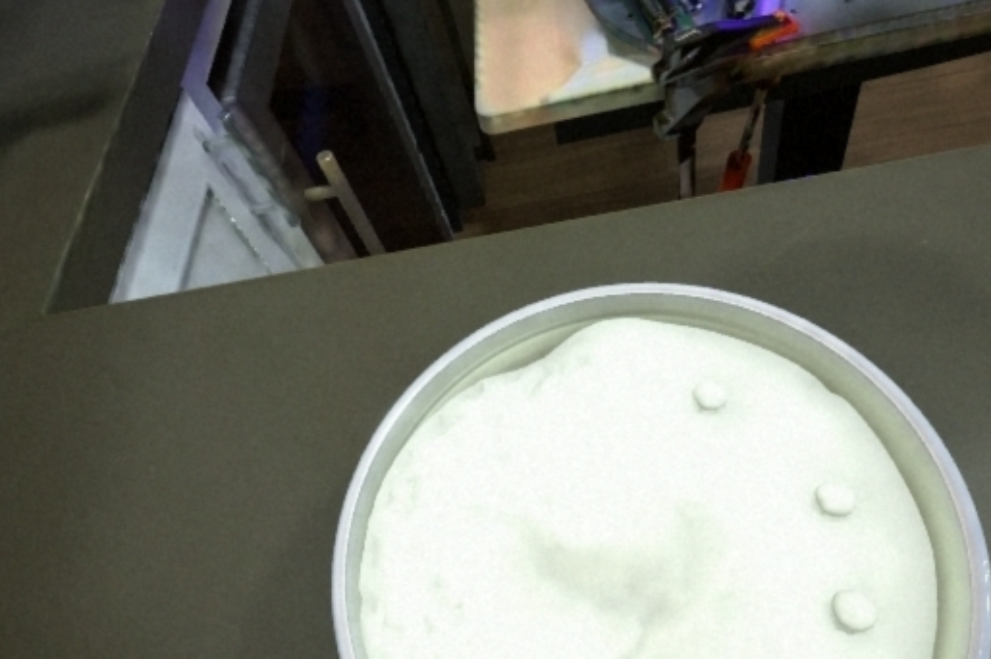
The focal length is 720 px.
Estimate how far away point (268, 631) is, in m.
0.274
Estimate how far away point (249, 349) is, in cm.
35.2
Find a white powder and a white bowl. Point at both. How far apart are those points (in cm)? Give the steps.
White powder: at (631, 528), depth ≈ 21.3 cm
White bowl: at (770, 324), depth ≈ 21.6 cm
Gap across the image ≈ 7.3 cm
Depth gap = 21.6 - 21.3 = 0.3 cm
Total distance = √(gap across the image² + depth gap²) = √(7.3² + 0.3²) = 7.3 cm
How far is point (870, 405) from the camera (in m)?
0.199
